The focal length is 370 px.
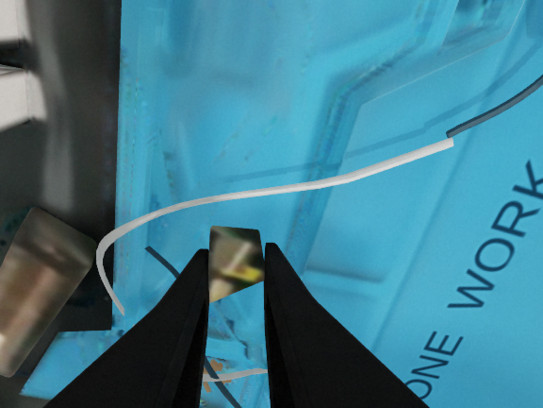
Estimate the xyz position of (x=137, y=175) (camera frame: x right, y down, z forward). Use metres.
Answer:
(-0.037, -0.008, 0.100)

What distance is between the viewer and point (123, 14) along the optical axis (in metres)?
0.087

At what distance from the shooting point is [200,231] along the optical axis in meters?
0.113

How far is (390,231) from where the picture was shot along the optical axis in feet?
0.371

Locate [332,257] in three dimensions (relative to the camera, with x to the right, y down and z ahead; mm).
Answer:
(19, 17, 117)

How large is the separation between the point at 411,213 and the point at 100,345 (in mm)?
111

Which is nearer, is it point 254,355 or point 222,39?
point 222,39

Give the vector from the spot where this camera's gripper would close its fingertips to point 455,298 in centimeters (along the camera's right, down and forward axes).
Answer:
(7.1, 1.4, 0.9)

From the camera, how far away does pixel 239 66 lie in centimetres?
9.2

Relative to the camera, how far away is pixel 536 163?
0.104 metres

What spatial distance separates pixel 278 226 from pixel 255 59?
0.156 feet

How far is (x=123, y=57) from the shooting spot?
0.091m

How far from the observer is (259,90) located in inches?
3.73

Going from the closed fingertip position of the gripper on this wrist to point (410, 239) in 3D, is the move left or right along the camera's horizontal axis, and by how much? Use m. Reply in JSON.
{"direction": "right", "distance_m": 0.053}

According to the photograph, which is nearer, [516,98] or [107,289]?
[516,98]

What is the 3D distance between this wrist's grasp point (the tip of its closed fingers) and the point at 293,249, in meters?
0.018

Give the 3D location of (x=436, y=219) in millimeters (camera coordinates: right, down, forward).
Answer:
(48, 5, 111)

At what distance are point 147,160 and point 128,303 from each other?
5.1 centimetres

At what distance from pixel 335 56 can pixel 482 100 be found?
1.55 inches

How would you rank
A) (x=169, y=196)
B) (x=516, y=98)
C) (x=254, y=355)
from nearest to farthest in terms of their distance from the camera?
(x=516, y=98) → (x=169, y=196) → (x=254, y=355)

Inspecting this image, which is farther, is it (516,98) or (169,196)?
(169,196)

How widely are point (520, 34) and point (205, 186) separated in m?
0.087

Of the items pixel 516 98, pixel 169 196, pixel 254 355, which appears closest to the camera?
pixel 516 98

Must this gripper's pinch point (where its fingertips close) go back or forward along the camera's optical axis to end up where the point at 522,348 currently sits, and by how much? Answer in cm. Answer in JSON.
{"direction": "forward", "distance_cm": 1.9}

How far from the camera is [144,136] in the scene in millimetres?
95

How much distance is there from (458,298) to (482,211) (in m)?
0.032

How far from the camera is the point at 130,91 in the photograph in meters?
0.095
